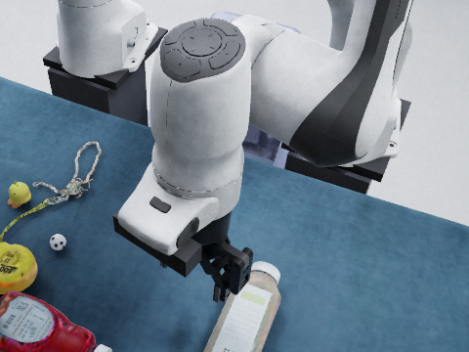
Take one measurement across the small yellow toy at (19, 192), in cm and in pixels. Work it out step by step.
Actual span ≈ 4.0 cm
Opposite edges: (18, 207), (21, 181)
Span in pixels = √((21 - 18)² + (207 - 181)²) = 26 px
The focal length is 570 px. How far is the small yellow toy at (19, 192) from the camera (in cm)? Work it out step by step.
Distance = focal length · actual span / span in pixels = 570 · 4.0 / 26 = 87.7 cm
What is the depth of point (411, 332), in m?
0.73
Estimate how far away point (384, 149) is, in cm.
91.3
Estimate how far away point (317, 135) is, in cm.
47.3
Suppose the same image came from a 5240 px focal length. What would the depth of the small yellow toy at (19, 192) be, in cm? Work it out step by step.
Distance = focal length · actual span / span in pixels = 5240 · 4.0 / 26 = 806.2 cm
